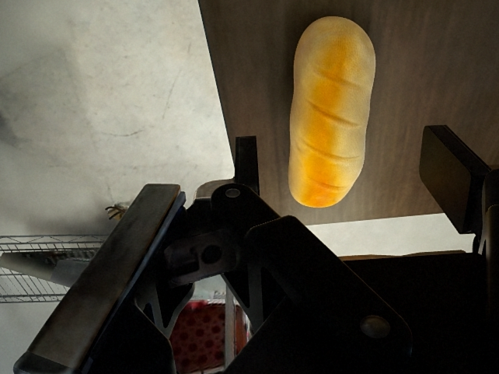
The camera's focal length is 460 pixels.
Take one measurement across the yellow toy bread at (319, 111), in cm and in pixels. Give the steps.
True span ≈ 3.1 cm
Opposite edges: (290, 109), (369, 115)
Span in the image = sqrt((369 - 290)^2 + (115 - 109)^2) = 79 px
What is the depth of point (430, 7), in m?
0.17
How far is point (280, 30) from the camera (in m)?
0.17
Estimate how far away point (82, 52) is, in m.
1.02
